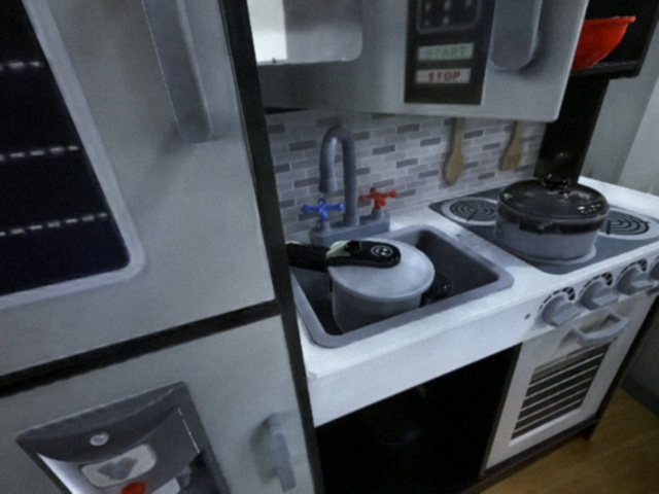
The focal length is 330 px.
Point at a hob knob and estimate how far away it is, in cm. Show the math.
Location: (562, 312)
Opposite edges: (549, 326), (570, 301)
Size in pixels = sqrt((570 - 549)**2 + (326 - 301)**2) = 33 px
Actual size ~ 3.9 cm
Distance from the camera = focal length * actual size / size in pixels = 330 * 3.9 / 33 = 39.0 cm
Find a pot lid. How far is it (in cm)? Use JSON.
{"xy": [533, 191], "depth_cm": 42.6}
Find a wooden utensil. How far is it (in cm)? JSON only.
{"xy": [511, 161], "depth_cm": 63.8}
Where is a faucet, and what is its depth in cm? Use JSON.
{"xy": [349, 146], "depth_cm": 43.9}
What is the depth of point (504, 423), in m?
0.548
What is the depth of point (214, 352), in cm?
25.9
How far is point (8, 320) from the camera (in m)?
0.196
